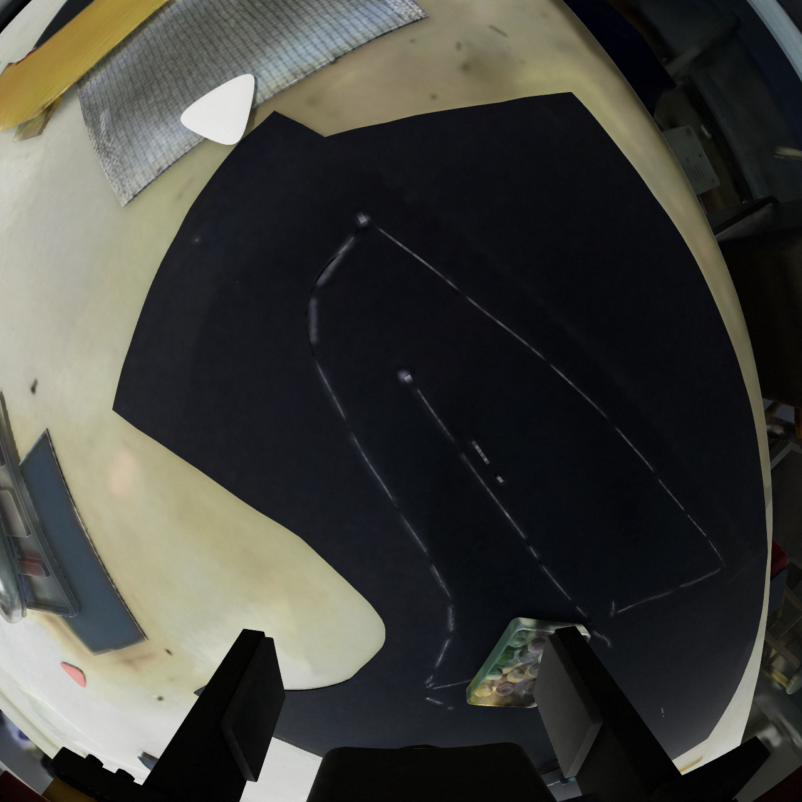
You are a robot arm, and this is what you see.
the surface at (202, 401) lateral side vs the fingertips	left
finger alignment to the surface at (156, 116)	left by 148 mm / up by 243 mm
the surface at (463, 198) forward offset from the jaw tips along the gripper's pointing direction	92 mm
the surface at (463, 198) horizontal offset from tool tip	right by 28 mm
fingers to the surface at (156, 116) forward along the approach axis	85 mm
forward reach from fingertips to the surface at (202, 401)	103 mm
